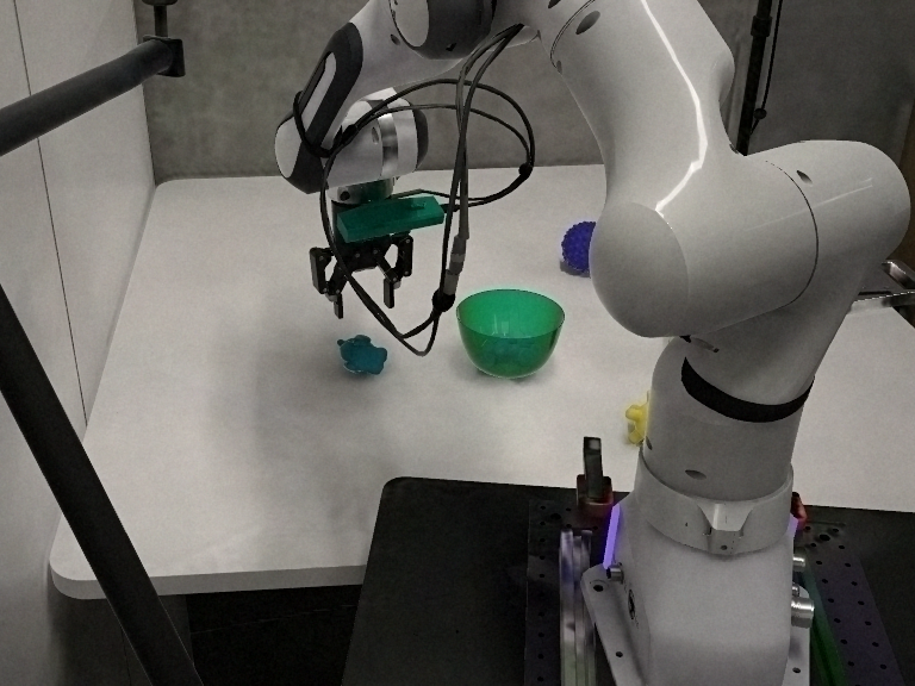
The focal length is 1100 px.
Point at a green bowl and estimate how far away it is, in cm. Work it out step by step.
Location: (533, 319)
Edge pixels: (460, 333), (559, 333)
Span in the image = 559 - 460 = 99 px
True span ≈ 13.6 cm
Depth = focal length · true span / span in the image = 1100 · 13.6 / 99 = 151.1 cm
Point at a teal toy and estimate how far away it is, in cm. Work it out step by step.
Location: (371, 357)
Edge pixels: (339, 351), (386, 356)
Span in the image = √((386 - 339)² + (356 - 351)²) = 47 px
True span ≈ 6.8 cm
Depth = focal length · true span / span in the image = 1100 · 6.8 / 47 = 159.1 cm
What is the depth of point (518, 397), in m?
1.498
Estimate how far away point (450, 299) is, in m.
0.941
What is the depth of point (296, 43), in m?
2.138
